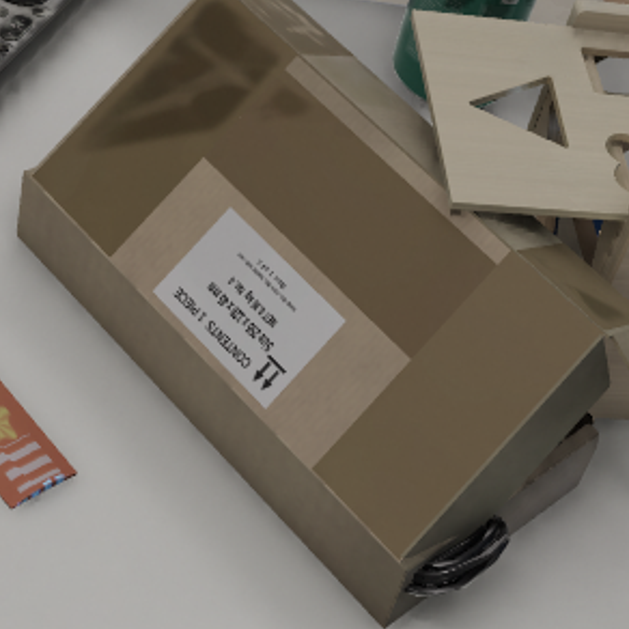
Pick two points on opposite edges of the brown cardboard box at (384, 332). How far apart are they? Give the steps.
Actual size ~ 27.0 cm
Edge pixels: (132, 62), (548, 508)
Apparent size = sqrt((548 - 132)**2 + (508 - 62)**2) = 610 px
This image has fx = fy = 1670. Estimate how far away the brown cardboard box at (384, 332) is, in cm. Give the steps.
Distance from the camera = focal length * actual size / apparent size = 1670 * 27.0 / 610 = 73.9 cm
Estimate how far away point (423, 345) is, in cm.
67.7
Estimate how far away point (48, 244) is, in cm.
75.7
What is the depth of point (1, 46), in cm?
83.0
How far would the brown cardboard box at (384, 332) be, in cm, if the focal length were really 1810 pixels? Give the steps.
Distance from the camera = focal length * actual size / apparent size = 1810 * 27.0 / 610 = 80.1 cm
